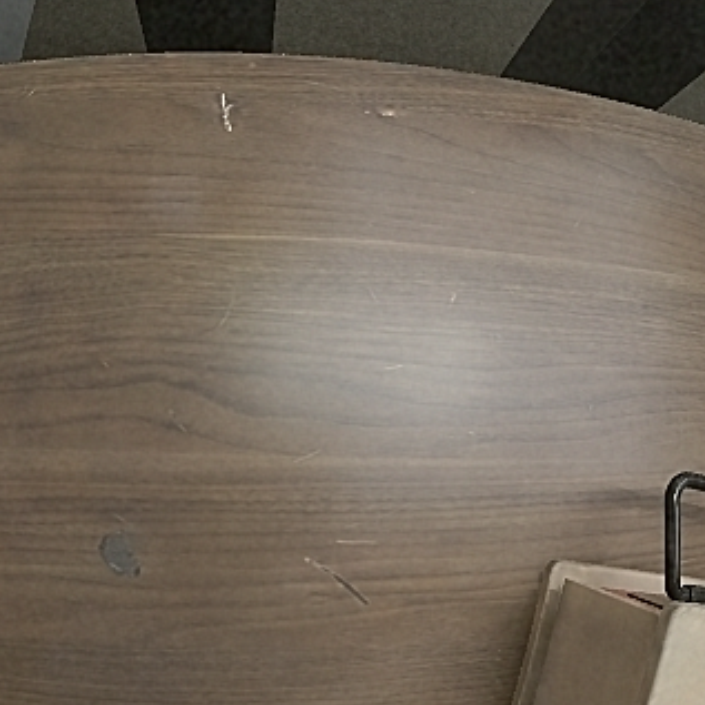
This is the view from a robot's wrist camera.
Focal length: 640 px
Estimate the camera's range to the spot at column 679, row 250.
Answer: 34.9 cm
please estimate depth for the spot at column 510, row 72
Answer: 90.4 cm
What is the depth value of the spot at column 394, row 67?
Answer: 33.5 cm
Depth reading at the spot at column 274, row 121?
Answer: 31.9 cm
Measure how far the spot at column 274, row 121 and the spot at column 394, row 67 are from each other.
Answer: 7.6 cm
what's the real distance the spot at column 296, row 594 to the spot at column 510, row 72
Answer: 86.7 cm
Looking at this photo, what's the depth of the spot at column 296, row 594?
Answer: 28.6 cm
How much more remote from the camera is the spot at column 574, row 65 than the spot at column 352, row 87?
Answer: 37.9 cm
